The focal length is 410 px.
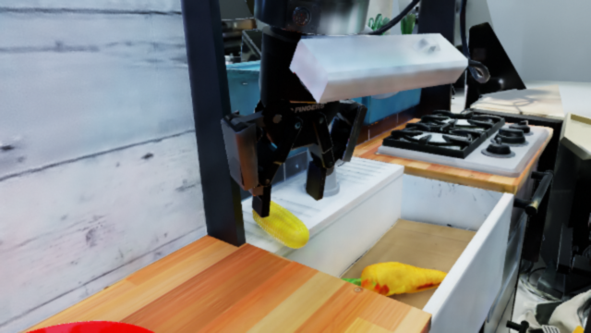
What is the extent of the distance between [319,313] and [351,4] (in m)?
0.232

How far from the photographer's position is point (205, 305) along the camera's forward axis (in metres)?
0.338

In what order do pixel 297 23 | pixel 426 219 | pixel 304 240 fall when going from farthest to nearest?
pixel 426 219, pixel 304 240, pixel 297 23

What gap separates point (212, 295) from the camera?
0.350 meters

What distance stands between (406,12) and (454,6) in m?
0.575

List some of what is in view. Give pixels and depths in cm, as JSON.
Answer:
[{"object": "yellow corn toy", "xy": [293, 237], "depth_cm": 40.4}, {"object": "stove knob", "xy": [491, 148], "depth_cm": 64.7}]

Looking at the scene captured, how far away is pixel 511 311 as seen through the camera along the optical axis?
948mm

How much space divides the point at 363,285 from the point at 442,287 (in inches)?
4.65

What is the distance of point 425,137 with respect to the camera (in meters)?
0.675

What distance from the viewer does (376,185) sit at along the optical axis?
0.584 metres

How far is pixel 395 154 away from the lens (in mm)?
690

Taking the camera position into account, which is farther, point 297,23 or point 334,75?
point 297,23

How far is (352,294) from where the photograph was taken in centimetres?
34.6

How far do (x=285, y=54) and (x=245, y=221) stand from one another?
23.7cm

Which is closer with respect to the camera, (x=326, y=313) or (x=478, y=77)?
(x=326, y=313)

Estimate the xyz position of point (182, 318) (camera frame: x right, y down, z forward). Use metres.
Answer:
(-0.089, 0.119, 0.323)

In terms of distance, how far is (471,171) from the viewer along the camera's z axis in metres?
0.620

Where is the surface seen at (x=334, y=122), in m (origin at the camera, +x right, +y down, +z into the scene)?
(0.040, -0.044, 0.416)
